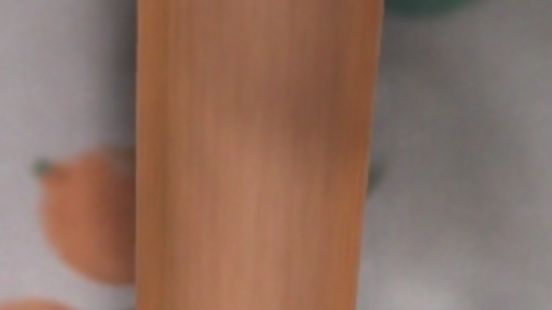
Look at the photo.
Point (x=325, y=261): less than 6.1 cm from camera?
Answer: No.
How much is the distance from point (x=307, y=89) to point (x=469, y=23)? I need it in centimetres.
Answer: About 3.3 cm.
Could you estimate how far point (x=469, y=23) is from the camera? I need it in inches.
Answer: Estimated at 6.3 in.
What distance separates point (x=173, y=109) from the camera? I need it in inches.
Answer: Depth: 5.4 in.
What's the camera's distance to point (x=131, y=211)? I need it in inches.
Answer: The camera is 6.6 in from point (x=131, y=211).
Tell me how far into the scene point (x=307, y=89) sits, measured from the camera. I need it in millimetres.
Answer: It's roughly 135 mm from the lens.
